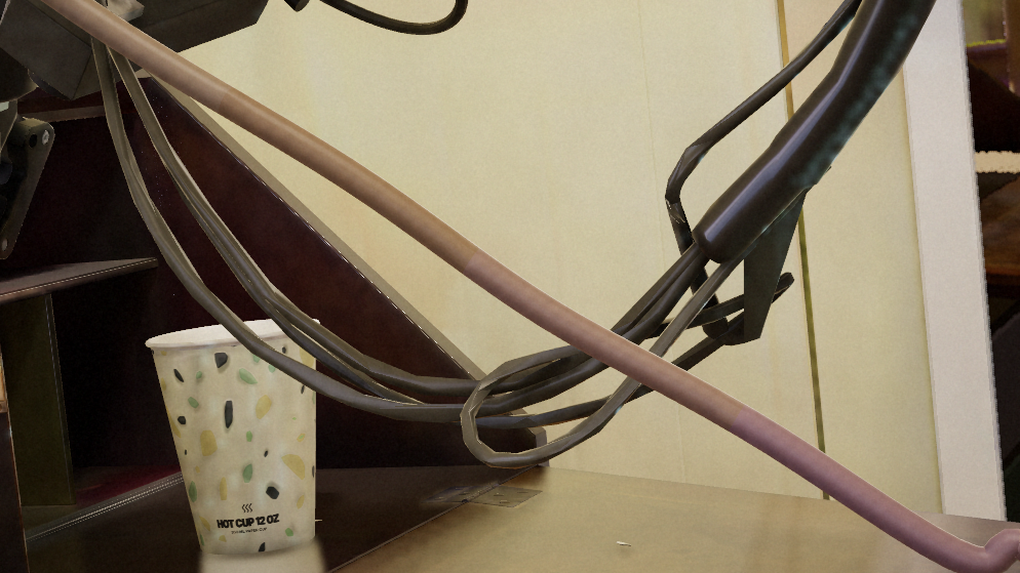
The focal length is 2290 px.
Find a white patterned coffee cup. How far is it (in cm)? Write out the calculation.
Pixel: (248, 468)
Opposite edges: (177, 453), (315, 416)
Apparent size = √((315 - 177)² + (453 - 416)²) = 143 px
Actual size ≈ 7.3 cm
Distance from the camera = focal length · actual size / apparent size = 2290 · 7.3 / 143 = 116.9 cm
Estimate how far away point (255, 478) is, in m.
1.148
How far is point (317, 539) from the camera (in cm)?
117.7
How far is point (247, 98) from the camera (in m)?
0.285
